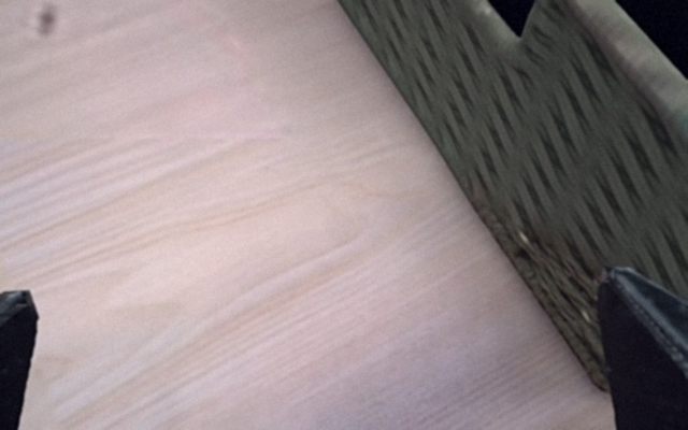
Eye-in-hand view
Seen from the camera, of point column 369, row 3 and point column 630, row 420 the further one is point column 369, row 3.
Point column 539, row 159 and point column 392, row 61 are 95mm apart.
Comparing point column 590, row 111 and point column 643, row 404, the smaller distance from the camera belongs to point column 643, row 404.
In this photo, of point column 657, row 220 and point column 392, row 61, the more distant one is point column 392, row 61.
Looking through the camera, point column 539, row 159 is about 239mm away.
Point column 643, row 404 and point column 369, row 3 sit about 243mm from each other.
